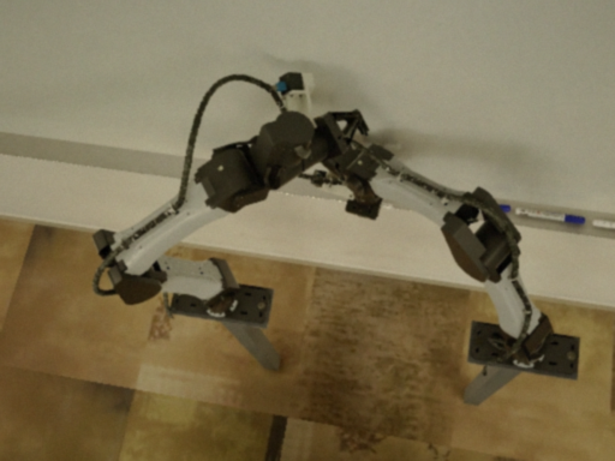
farther item, pixel (543, 97) vs the blue marker located at (553, 217) ... The blue marker located at (553, 217).
distance between pixel (95, 219) and the blue marker located at (553, 217) ... 1.48 m.
camera-nearest of pixel (95, 219) and pixel (515, 295) ... Pixel (515, 295).
